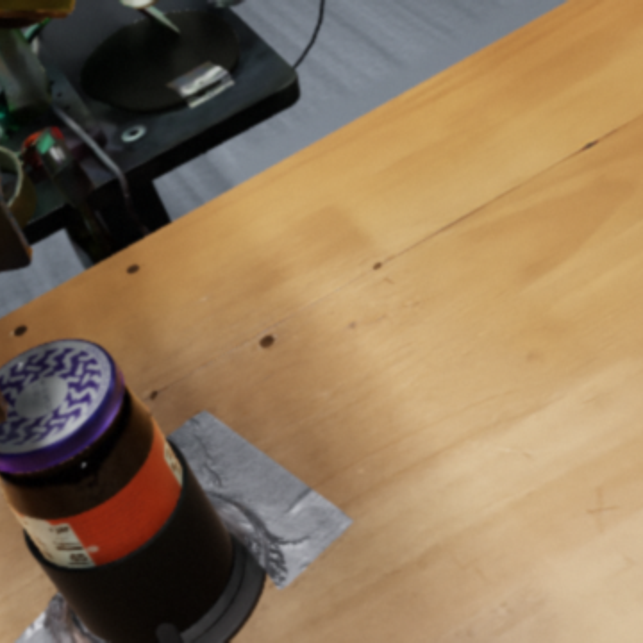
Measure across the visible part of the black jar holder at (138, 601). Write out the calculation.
True size ≈ 7.7 cm
Opposite edges: (78, 618), (219, 518)
Size in the image = √((219 - 78)² + (618 - 518)²) = 173 px
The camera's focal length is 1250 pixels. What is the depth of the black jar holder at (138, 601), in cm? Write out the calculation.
Distance from the camera = focal length · true size / size in the image = 1250 · 7.7 / 173 = 55.6 cm
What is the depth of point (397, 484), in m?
0.592
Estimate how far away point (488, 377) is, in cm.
62.2
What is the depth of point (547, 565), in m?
0.533
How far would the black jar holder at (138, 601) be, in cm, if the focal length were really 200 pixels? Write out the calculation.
Distance from the camera = focal length · true size / size in the image = 200 · 7.7 / 173 = 8.9 cm
